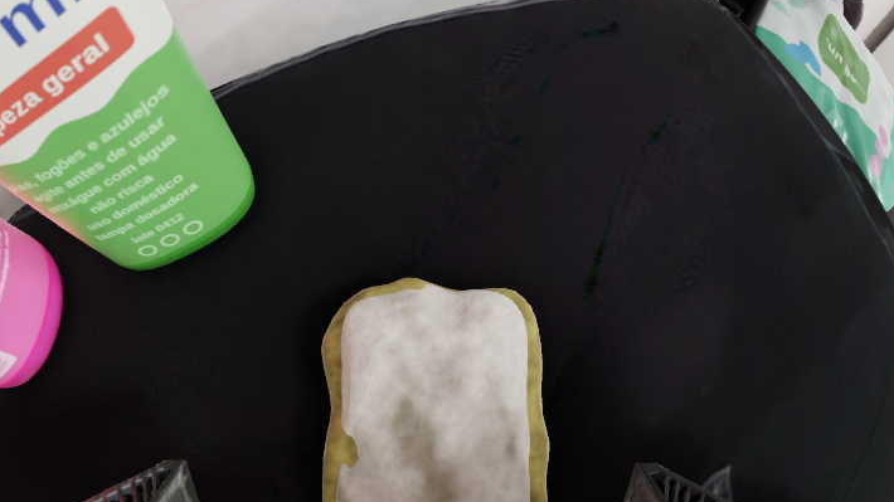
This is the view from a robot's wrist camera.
### If I want the fingers aimed exactly at the yellow sponge near (474, 379), how do I shift them without going forward? Use a full sentence.
To line the gripper up with the yellow sponge near (474, 379), it should move 1.1 centimeters right and 1.6 centimeters up.

### How much space is there between your fingertips and pixel (52, 267)? Use a full sentence.
Measured at the fingertips, my distance to pixel (52, 267) is 17.3 centimeters.

### what's the in-plane offset to pixel (379, 13) from the tool tip's line
Use a full sentence.
Depth aside, aligning with pixel (379, 13) needs a move of 3.3 centimeters left and 18.7 centimeters up.

### Tell me how much farther the gripper must advance to line up with the yellow sponge near (474, 379). Use a full sentence.
The forward offset of the yellow sponge near (474, 379) from the gripper's fingertips along the gripper's pointing direction is 1.2 centimeters.

